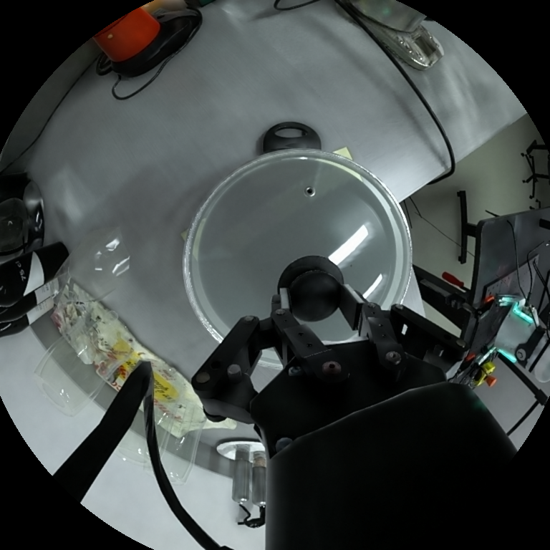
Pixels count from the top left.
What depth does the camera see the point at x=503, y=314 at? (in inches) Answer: around 13.8 in
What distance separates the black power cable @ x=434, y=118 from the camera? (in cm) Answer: around 18.7 cm
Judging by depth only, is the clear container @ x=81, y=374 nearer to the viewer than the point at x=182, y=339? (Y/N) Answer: Y
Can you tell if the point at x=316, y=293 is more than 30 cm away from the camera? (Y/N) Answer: N
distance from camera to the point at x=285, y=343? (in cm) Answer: around 9.5 cm
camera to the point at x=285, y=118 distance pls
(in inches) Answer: around 9.3 in
